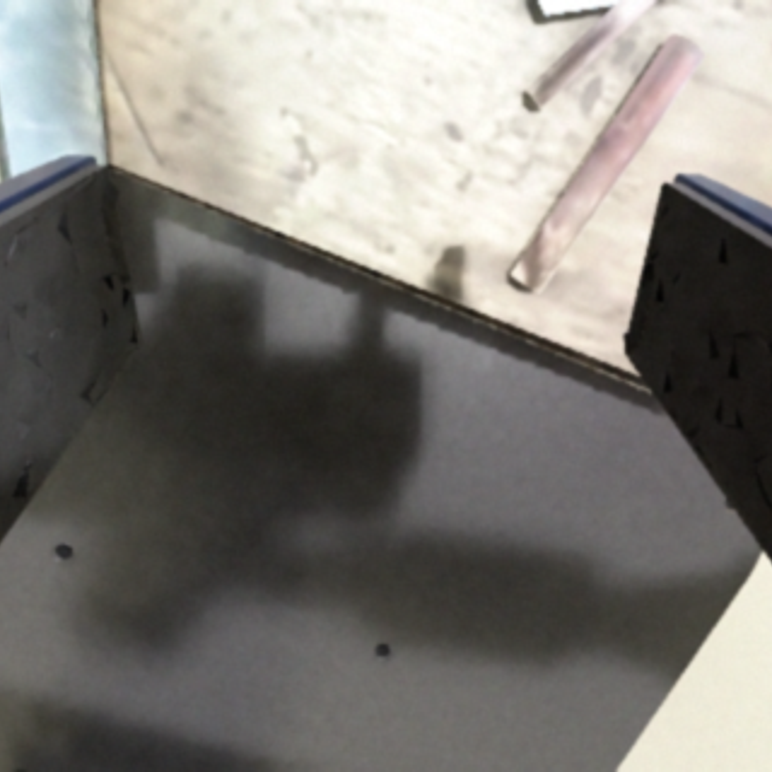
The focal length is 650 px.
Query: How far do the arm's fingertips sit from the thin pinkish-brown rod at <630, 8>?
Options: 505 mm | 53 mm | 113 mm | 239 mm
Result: 113 mm
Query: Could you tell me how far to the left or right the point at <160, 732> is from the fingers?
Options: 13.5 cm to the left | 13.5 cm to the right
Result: 13.5 cm to the left
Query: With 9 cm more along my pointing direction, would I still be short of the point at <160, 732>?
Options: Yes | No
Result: Yes
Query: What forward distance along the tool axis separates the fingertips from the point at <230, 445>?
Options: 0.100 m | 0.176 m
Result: 0.176 m
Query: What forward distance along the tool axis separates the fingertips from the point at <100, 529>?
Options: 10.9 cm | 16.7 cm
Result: 16.7 cm
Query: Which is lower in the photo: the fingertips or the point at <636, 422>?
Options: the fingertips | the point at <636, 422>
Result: the point at <636, 422>
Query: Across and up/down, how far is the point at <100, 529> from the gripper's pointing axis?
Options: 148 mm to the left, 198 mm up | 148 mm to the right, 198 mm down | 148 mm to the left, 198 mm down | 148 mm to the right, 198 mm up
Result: 148 mm to the left, 198 mm down
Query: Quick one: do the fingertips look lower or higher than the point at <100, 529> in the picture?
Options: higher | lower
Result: higher
